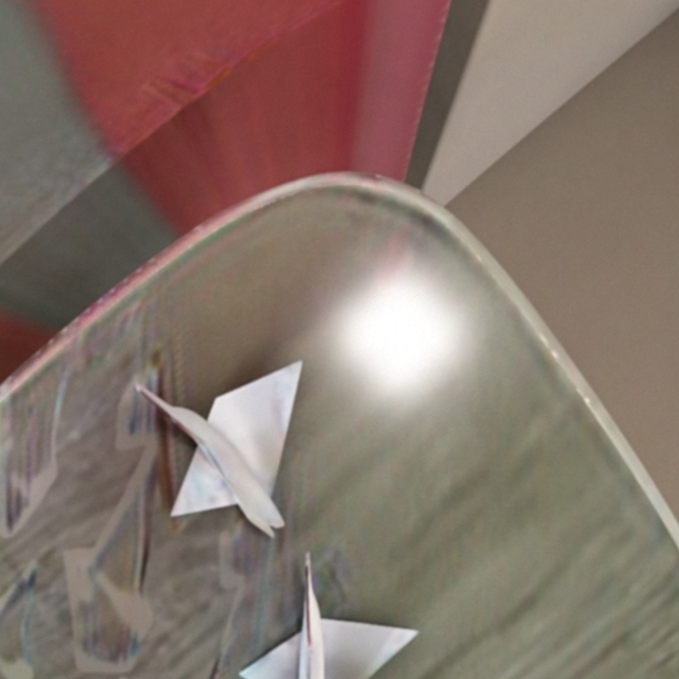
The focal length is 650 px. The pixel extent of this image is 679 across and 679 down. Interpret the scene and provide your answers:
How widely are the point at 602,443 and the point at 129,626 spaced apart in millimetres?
153

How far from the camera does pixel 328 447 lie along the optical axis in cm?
18.1

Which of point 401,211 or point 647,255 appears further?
point 647,255

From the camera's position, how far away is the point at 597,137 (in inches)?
38.80

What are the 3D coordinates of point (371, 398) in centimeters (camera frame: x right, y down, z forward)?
(0.9, 1.7, 18.3)

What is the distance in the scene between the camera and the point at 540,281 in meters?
0.949

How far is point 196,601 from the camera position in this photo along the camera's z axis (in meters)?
0.174

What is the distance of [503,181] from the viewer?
38.23 inches

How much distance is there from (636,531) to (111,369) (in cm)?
16.7

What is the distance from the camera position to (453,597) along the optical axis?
175mm

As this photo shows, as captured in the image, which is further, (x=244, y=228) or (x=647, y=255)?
(x=647, y=255)

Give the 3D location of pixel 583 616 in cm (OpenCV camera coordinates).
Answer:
(7.4, 8.4, 17.5)

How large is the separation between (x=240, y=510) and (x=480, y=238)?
840 mm

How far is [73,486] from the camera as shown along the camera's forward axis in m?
0.179

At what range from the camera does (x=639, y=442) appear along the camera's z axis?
0.916 meters

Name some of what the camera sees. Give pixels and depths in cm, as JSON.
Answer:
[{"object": "paper crane", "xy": [313, 677], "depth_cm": 14.2}]

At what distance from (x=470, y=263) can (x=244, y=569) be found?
112mm
